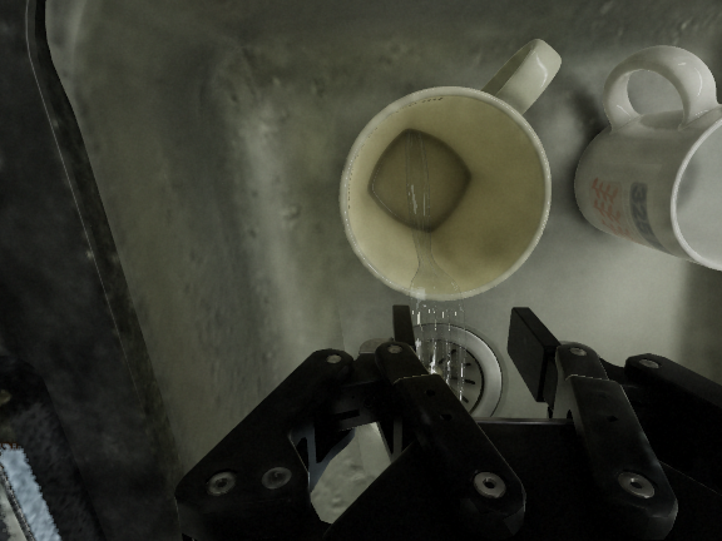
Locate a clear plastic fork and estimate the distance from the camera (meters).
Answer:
(424, 291), 0.171 meters

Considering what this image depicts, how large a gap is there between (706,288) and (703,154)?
0.108 m

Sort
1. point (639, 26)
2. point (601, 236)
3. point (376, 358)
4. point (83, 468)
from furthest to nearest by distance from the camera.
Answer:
point (601, 236)
point (639, 26)
point (83, 468)
point (376, 358)

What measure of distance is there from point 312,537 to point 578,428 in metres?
0.059

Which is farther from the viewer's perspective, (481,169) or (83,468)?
(481,169)

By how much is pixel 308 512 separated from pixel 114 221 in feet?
0.422

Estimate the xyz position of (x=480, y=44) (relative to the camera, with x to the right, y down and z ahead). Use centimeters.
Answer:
(7.5, -13.9, 23.6)

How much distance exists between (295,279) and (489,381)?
179mm

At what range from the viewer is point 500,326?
0.301m

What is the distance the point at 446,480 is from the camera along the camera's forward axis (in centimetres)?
6.9

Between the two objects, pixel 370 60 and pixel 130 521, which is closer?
pixel 130 521

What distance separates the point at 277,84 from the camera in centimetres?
24.9

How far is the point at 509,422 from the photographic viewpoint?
91 millimetres

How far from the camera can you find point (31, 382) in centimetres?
15.2

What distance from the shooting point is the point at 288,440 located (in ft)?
0.276

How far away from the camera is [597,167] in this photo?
0.236m

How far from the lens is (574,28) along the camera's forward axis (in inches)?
9.04

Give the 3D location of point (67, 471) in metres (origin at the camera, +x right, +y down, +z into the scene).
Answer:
(-0.114, 0.079, 0.161)
